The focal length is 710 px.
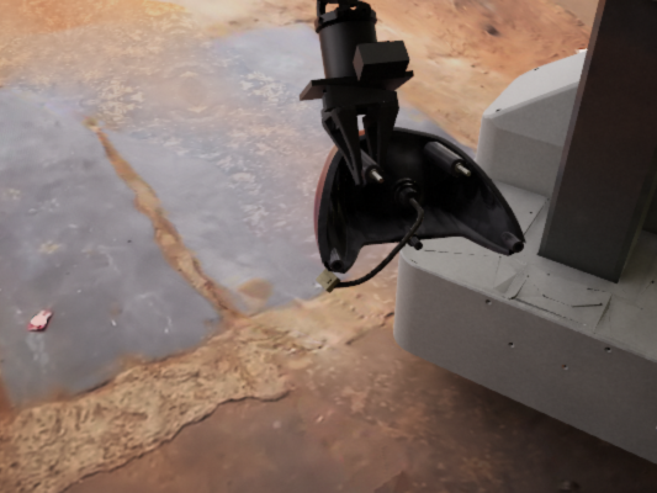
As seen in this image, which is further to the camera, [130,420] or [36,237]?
[36,237]

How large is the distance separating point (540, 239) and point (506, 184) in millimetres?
150

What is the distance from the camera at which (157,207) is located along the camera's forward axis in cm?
161.0

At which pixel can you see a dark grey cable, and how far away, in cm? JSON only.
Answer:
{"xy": [407, 239], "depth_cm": 69.4}

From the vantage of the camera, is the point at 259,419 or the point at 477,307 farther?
the point at 259,419

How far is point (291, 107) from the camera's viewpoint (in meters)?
1.971

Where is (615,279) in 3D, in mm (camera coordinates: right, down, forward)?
(419, 48, 1032)

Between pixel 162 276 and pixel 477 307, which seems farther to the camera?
pixel 162 276

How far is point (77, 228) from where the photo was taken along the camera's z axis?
5.086 feet

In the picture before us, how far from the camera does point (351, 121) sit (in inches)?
26.69

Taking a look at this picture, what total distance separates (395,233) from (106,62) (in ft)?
5.628

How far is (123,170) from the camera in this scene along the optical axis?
1.726m

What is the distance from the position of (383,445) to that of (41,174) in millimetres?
1086

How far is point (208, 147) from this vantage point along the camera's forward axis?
1811mm

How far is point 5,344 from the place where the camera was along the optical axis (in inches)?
50.69

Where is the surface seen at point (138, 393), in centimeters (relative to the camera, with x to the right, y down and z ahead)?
(-31.7, 24.6, 119.9)

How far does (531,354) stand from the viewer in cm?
102.4

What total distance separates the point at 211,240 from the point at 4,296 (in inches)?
16.24
